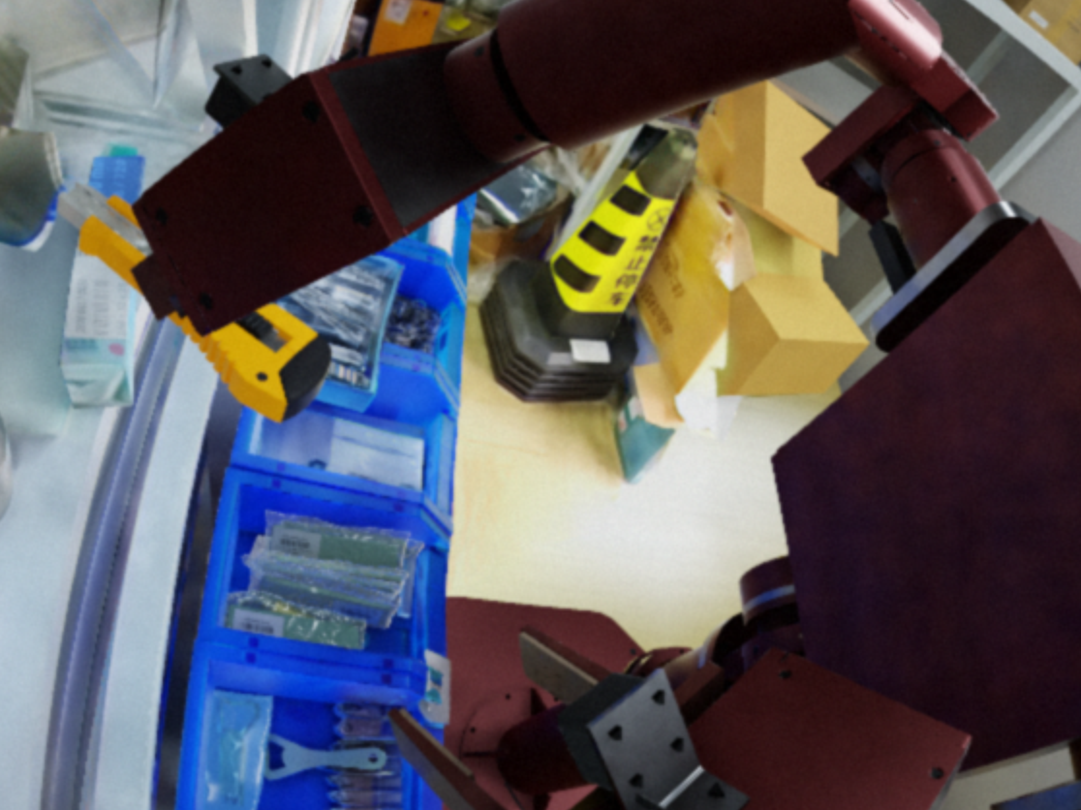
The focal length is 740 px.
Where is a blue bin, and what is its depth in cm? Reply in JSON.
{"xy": [239, 520], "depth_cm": 51.0}
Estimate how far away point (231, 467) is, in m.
0.469
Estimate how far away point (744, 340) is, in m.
1.497
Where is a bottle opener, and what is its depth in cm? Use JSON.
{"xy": [308, 758], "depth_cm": 44.5}
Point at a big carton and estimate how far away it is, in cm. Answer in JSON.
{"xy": [717, 262], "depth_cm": 150.3}
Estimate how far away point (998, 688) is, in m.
0.348
